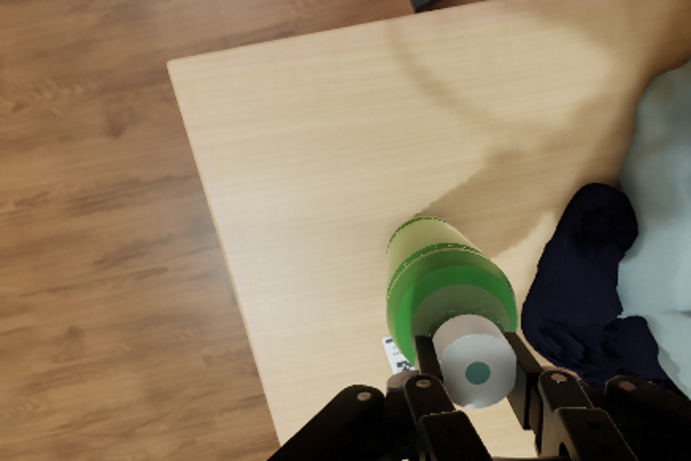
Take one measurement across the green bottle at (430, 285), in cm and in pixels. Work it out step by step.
Physical span ≈ 5.5 cm
Edge pixels: (386, 300), (495, 264)
Apparent span = √((495 - 386)² + (300 - 264)²) = 115 px
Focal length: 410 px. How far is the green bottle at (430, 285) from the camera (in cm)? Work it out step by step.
Depth = focal length · physical span / apparent span = 410 · 5.5 / 115 = 19.6 cm
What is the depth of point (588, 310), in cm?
31.8
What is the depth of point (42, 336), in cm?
82.1
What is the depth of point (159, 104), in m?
0.719
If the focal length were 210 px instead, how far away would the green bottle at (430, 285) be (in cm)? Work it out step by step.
Depth = focal length · physical span / apparent span = 210 · 5.5 / 115 = 10.0 cm
